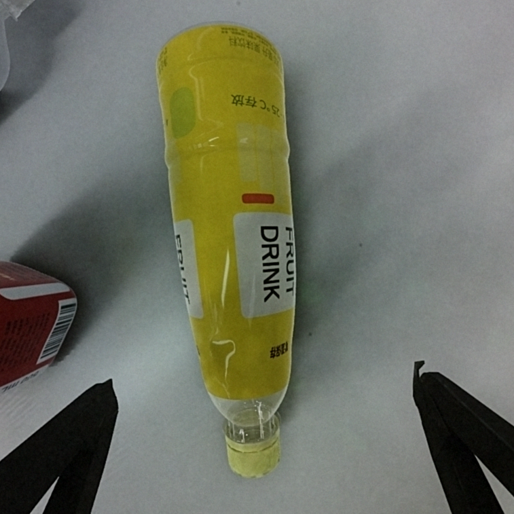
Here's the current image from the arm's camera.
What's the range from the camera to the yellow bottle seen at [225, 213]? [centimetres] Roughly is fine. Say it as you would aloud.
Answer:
Twelve centimetres.
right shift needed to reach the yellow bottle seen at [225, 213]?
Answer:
No.
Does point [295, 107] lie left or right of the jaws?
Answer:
Right.
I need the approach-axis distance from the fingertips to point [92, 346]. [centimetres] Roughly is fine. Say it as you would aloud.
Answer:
Eight centimetres.
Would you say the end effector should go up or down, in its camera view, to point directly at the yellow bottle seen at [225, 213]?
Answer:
Up.
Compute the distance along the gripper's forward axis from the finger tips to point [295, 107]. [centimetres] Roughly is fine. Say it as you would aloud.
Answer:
Fifteen centimetres.
